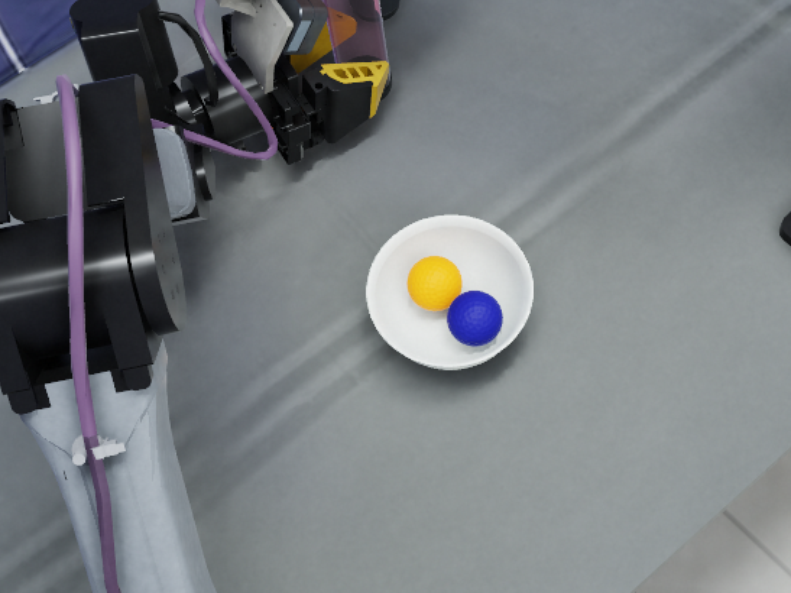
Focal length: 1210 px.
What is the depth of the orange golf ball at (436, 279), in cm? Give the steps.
True size: about 3.8 cm
Edge pixels: (415, 302), (453, 263)
Size in pixels = sqrt((453 - 415)^2 + (302 - 263)^2) = 54 px
Distance from the camera = focal length * true size / size in pixels = 1210 * 3.8 / 54 = 85.1 cm
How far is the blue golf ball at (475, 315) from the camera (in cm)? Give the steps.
True size: about 3.8 cm
Edge pixels: (475, 291), (475, 346)
Size in pixels = 346 - 291 = 55 px
Distance from the camera = focal length * true size / size in pixels = 1210 * 3.8 / 55 = 83.6 cm
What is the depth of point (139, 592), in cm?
56.8
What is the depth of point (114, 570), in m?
0.551
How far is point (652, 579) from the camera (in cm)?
150.7
